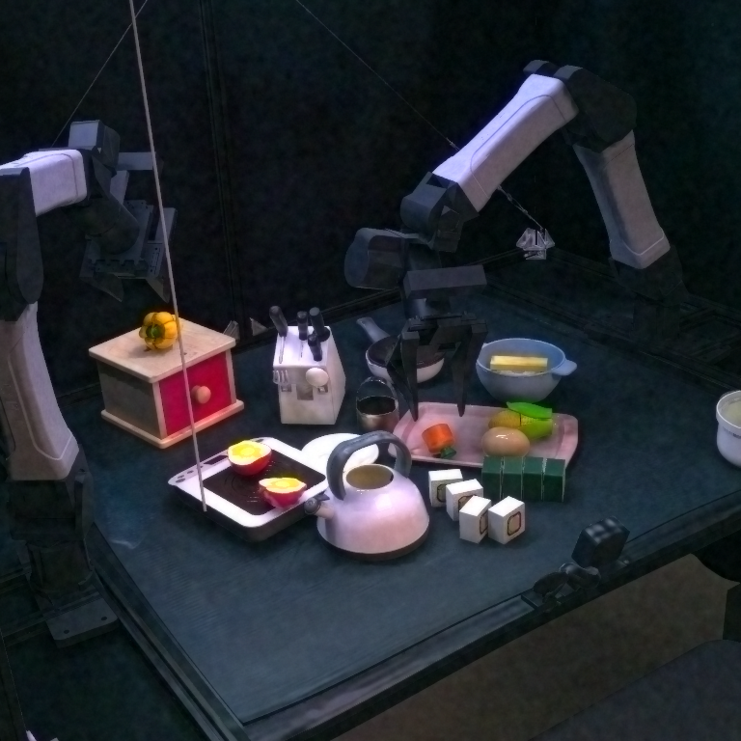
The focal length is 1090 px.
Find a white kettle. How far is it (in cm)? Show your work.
Location: (374, 494)
Endpoints: (345, 440), (380, 560)
Size in the image = sqrt((380 - 345)**2 + (560 - 440)**2) = 125 px
True size ~ 13.5 cm
Depth = focal length * true size / size in the image = 1090 * 13.5 / 125 = 117.7 cm
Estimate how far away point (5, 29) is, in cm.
139.8
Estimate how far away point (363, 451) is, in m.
1.391
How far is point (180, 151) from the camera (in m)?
1.574
